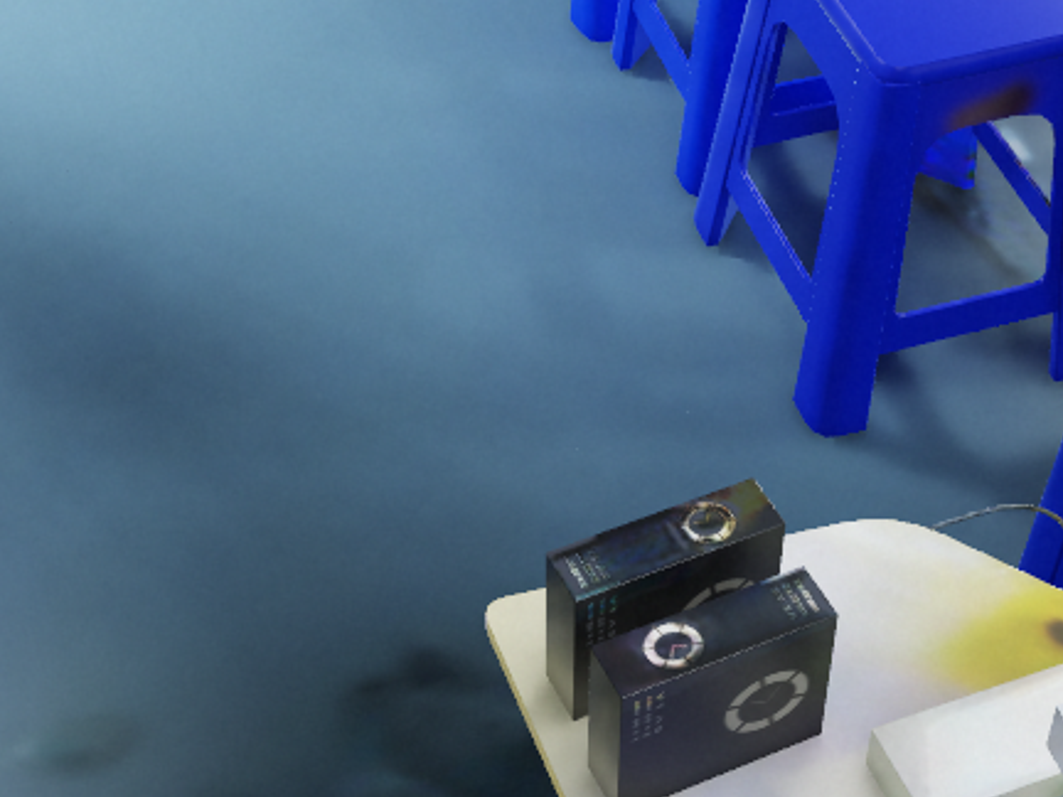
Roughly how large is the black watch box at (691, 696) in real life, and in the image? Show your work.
Actual size ≈ 16.8 cm
Endpoints: (588, 738), (833, 639)
Size in the image = √((833 - 588)² + (738 - 639)²) = 264 px
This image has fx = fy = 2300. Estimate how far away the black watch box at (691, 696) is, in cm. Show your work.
Depth = focal length × actual size / size in the image = 2300 × 16.8 / 264 = 146.4 cm
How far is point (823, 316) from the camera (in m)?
2.453
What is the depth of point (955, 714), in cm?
149.8
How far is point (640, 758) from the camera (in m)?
1.449
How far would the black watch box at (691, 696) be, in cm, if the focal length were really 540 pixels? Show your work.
Depth = focal length × actual size / size in the image = 540 × 16.8 / 264 = 34.4 cm
